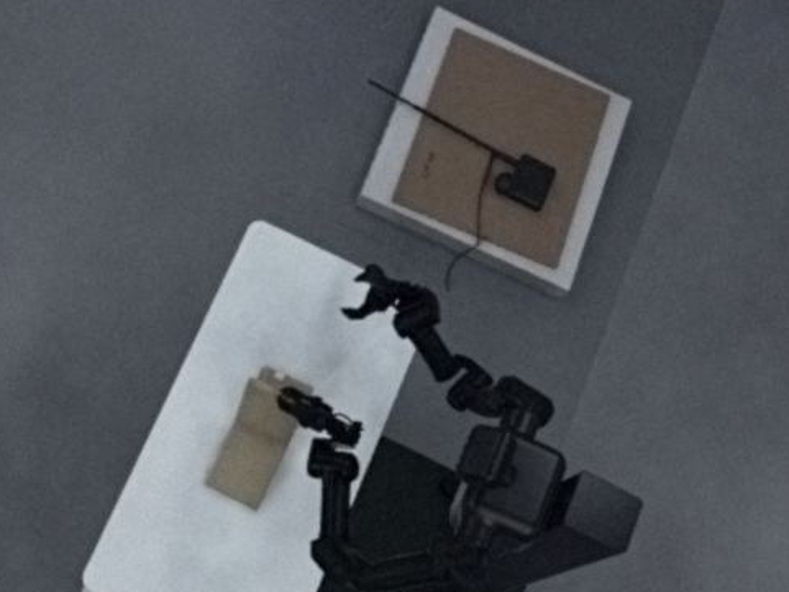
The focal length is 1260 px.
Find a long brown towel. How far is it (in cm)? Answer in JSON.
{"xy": [253, 438], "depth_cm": 353.3}
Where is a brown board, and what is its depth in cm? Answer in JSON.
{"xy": [435, 182], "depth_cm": 470.8}
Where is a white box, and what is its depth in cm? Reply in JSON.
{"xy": [404, 127], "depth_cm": 474.5}
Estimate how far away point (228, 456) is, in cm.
352.0
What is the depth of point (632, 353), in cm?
485.0
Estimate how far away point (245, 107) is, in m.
4.710
